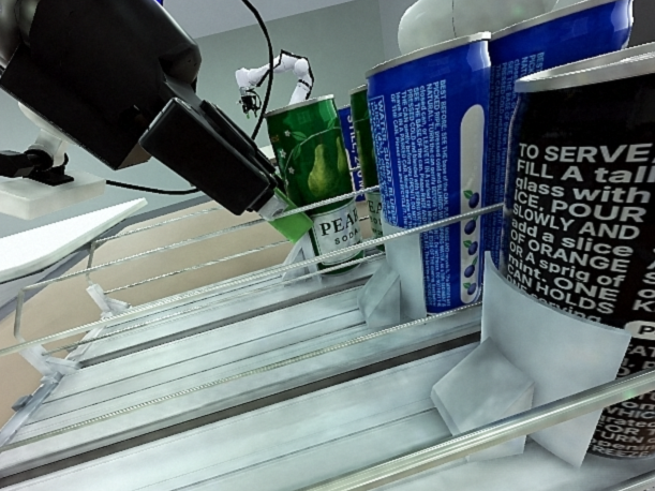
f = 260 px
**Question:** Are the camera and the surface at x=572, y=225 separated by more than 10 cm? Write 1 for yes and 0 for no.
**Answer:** 0

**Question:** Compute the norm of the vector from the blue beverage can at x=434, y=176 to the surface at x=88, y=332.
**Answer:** 30.8 cm.

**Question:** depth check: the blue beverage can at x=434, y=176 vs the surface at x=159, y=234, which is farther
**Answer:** The surface at x=159, y=234.

